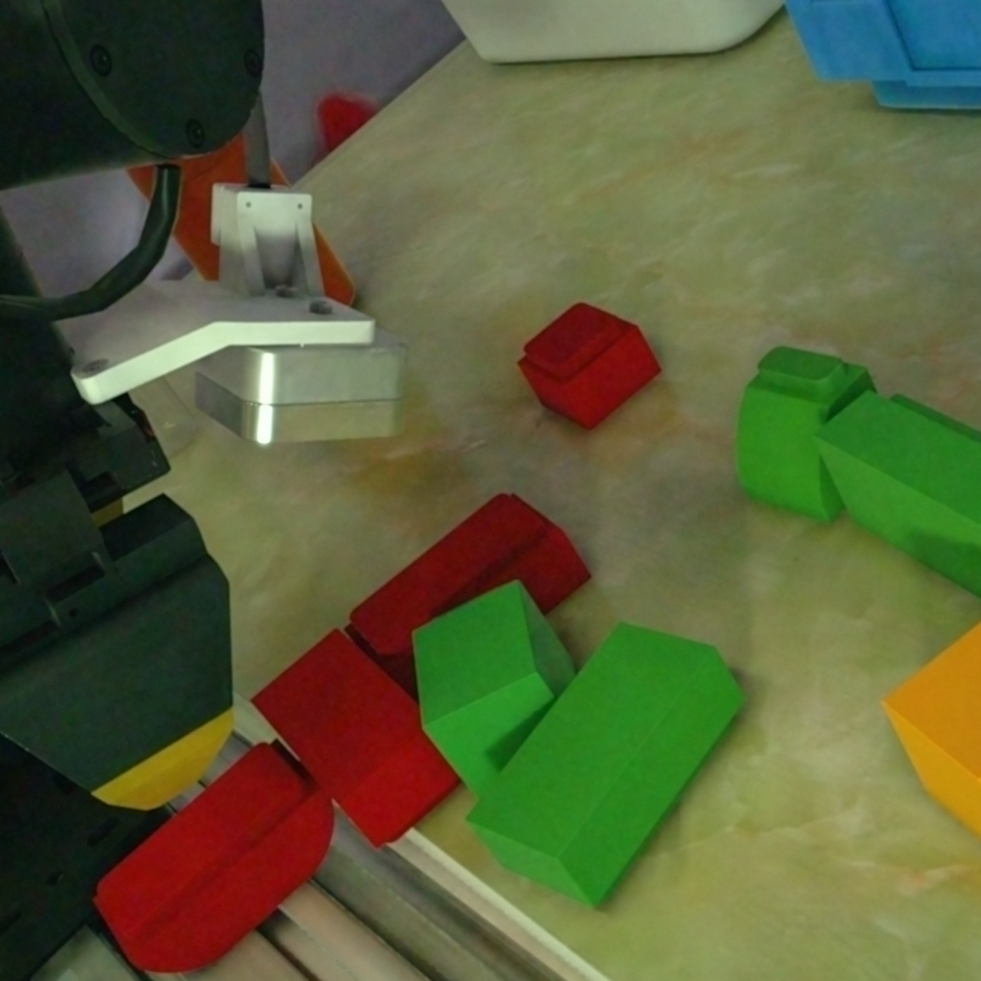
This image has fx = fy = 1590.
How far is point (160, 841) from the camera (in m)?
0.421
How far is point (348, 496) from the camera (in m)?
0.553
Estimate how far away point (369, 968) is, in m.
0.387
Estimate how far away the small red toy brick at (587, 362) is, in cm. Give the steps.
Physical span ≈ 3.7 cm
Edge pixels: (553, 321), (622, 404)
Span in the image = sqrt((622 - 553)^2 + (404 - 321)^2) = 108 px
Distance from the camera = focal length * physical span / span in the image = 1590 * 3.7 / 108 = 54.5 cm
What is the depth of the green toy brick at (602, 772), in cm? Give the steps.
Physical span ≈ 6.9 cm
Edge pixels: (521, 876), (704, 643)
Span in the image = sqrt((704 - 521)^2 + (876 - 643)^2) = 296 px
Distance from the camera = focal length * physical span / span in the image = 1590 * 6.9 / 296 = 37.1 cm
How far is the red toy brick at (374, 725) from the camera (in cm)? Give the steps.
Physical span ≈ 3.2 cm
Edge pixels: (314, 777), (410, 696)
Span in the image = sqrt((410 - 314)^2 + (777 - 696)^2) = 126 px
Distance from the camera = focal length * physical span / span in the image = 1590 * 3.2 / 126 = 40.4 cm
